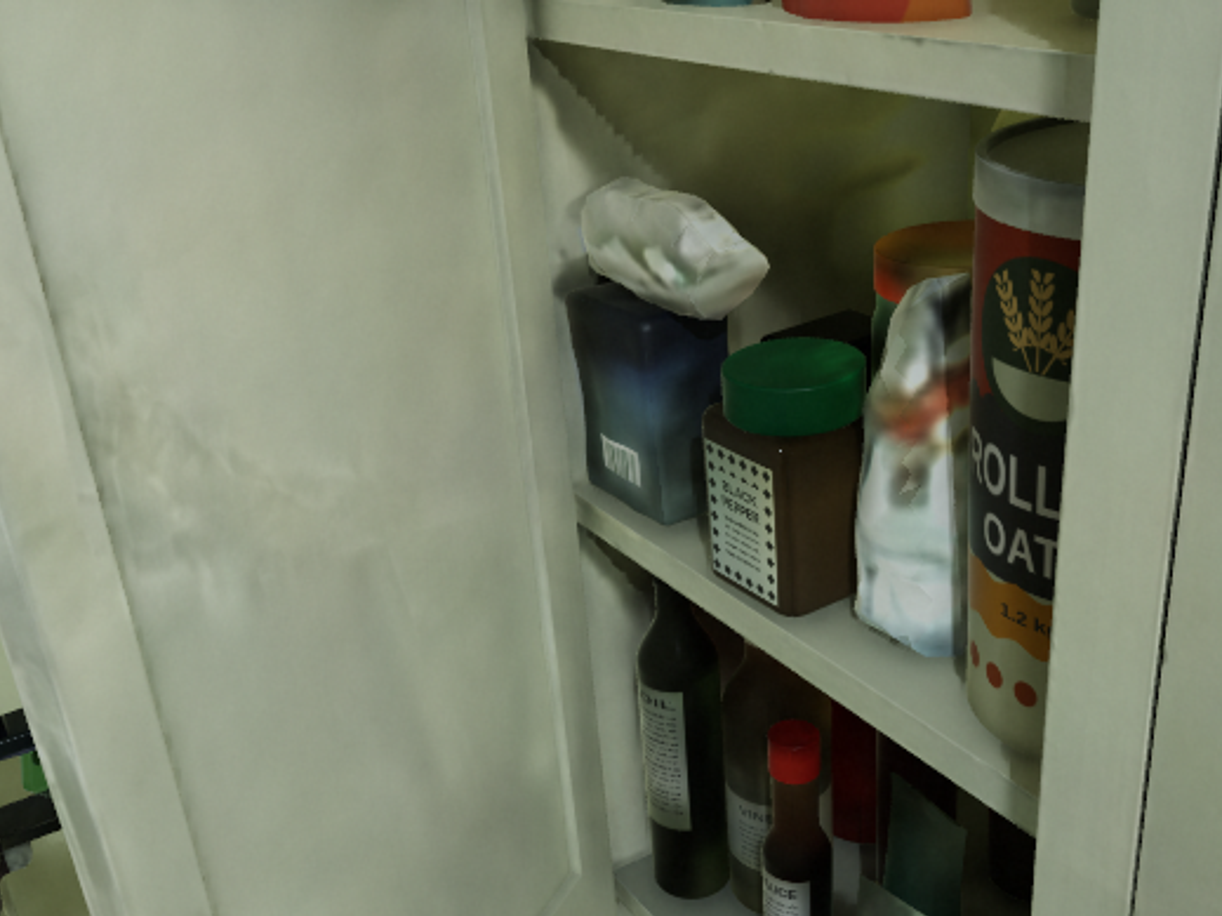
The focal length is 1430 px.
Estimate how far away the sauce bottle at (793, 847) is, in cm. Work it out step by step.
Real size ≈ 4.2 cm
Endpoints: (761, 849), (831, 846)
Size in the image = √((831 − 761)² + (849 − 846)²) = 70 px
Distance = focal length × real size / size in the image = 1430 × 4.2 / 70 = 85.8 cm
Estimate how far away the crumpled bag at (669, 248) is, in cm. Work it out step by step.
Real size ≈ 6.0 cm
Endpoints: (644, 298), (696, 195)
Size in the image = √((696 − 644)² + (298 − 195)²) = 115 px
Distance = focal length × real size / size in the image = 1430 × 6.0 / 115 = 74.6 cm
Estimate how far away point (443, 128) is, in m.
0.695
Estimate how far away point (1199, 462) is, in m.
0.428
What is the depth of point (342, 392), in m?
0.648
